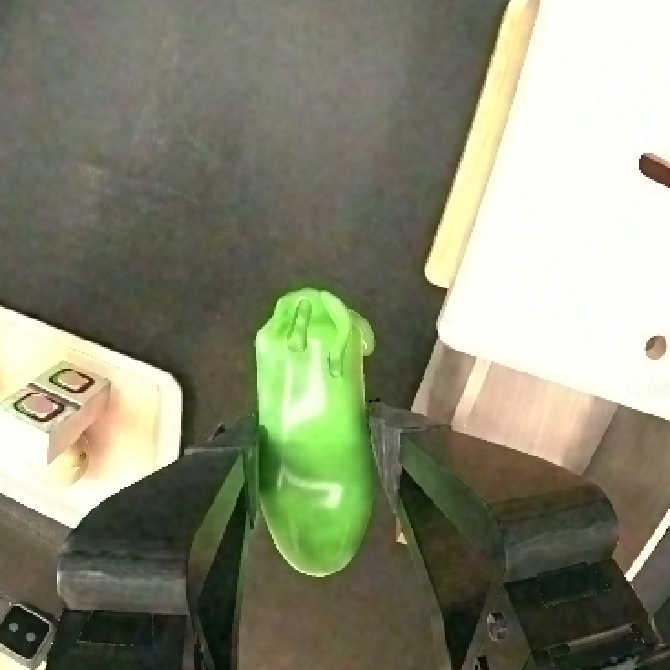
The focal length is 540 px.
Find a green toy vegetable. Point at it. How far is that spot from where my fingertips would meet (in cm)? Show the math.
Where the fingertips would meet: pixel (310, 419), depth ~ 14.7 cm
Green toy vegetable: pixel (300, 402), depth ~ 13.1 cm
Forward = object depth - fingertip depth = 13.1 - 14.7 = -1.6 cm
Right of the fingertips ~ -0.3 cm
Down from the fingertips ~ -0.6 cm
Total distance = sqrt(forward**2 + right**2 + down**2) = sqrt((-1.6)**2 + (-0.3)**2 + (-0.6)**2) = 1.7 cm
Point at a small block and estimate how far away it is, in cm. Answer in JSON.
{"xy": [52, 429], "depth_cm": 24.6}
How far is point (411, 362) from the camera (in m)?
0.28
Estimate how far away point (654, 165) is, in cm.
21.9
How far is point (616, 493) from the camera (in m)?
0.23
